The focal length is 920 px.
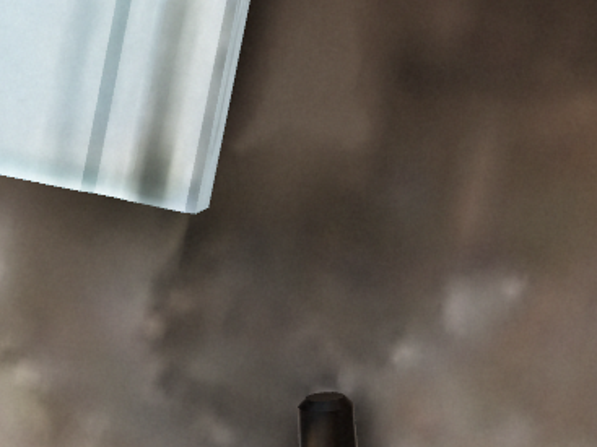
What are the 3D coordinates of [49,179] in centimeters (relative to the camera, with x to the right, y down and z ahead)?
(-2.0, -0.4, 7.6)

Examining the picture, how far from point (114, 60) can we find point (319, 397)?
0.171 ft

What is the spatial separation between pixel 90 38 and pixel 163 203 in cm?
1.5

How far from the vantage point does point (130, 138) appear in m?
0.077

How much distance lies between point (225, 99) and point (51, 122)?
1.5 centimetres

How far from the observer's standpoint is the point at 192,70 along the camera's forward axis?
7.5 cm

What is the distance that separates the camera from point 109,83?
2.99 inches

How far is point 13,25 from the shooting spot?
7.5cm

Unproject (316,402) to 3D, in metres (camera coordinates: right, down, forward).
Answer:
(0.002, 0.021, 0.109)

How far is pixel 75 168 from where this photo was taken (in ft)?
0.249

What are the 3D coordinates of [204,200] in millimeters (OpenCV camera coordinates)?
(-8, -2, 82)

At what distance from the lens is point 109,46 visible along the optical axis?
75mm

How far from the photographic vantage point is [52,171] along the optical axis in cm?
7.6

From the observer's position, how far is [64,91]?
0.076 m

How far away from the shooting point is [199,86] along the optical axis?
7.5 centimetres
